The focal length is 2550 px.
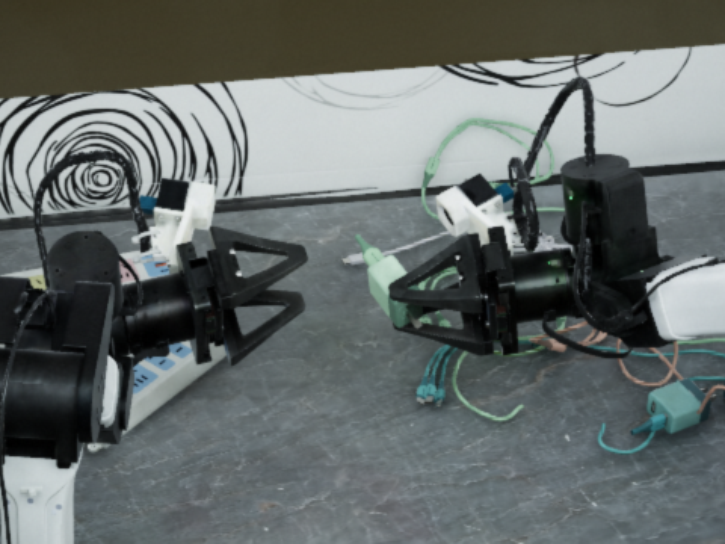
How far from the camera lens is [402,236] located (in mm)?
2585

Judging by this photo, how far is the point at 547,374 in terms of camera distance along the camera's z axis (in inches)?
95.59

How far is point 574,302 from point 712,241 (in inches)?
20.90

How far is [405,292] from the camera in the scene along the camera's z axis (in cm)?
210.2

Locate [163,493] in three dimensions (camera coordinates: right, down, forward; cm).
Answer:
(-17.7, 19.7, 227.8)

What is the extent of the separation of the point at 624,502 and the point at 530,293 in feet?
0.945

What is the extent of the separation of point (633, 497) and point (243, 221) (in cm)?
53.3

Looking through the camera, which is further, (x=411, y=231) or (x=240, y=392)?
(x=411, y=231)

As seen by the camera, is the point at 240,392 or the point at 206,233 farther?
the point at 206,233

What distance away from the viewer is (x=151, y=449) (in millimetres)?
2322

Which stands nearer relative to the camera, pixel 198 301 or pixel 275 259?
pixel 198 301

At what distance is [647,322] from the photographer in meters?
2.029

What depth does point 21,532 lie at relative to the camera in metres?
1.823

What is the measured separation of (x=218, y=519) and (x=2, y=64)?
3.526 ft

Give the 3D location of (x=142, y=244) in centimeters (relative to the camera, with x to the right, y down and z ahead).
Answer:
(-18.3, -2.3, 212.2)

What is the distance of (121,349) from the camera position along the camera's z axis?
6.809ft

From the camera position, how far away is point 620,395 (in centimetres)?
240.9
